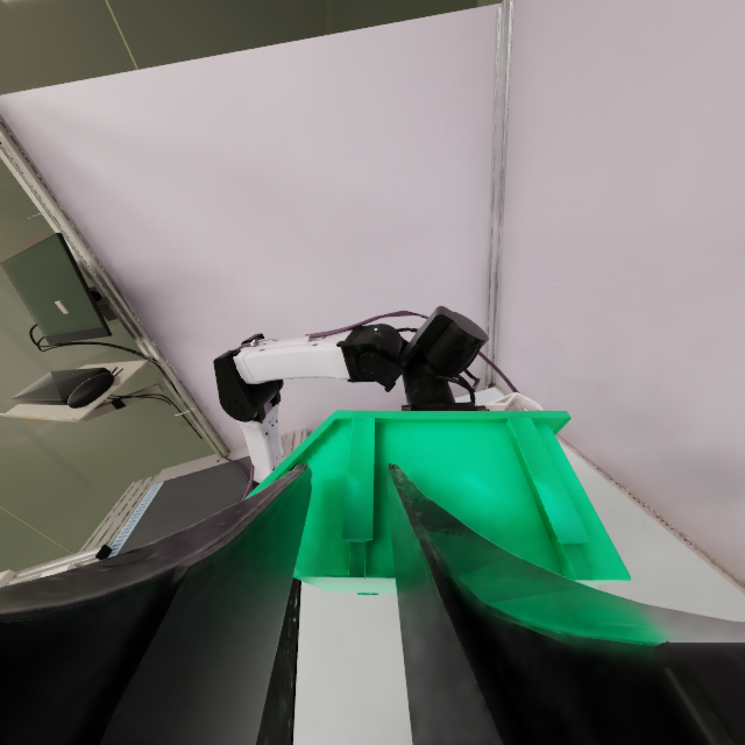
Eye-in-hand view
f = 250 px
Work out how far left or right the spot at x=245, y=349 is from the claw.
0.18m left.

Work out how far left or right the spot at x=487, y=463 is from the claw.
0.07m right.

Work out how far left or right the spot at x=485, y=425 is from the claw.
0.08m right.

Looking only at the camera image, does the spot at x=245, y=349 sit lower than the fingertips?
No.

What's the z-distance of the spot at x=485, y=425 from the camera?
0.15m.

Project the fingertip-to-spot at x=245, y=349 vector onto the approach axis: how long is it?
0.26m.

